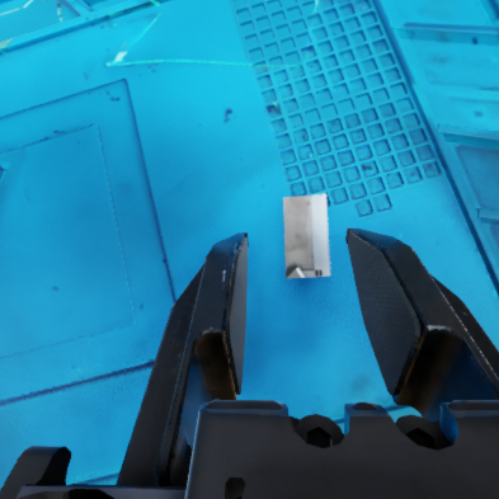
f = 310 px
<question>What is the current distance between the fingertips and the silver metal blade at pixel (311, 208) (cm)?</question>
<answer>2.7 cm</answer>
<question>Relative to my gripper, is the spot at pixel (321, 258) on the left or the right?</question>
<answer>right</answer>
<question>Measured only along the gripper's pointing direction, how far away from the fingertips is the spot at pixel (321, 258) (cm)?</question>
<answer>1.0 cm</answer>
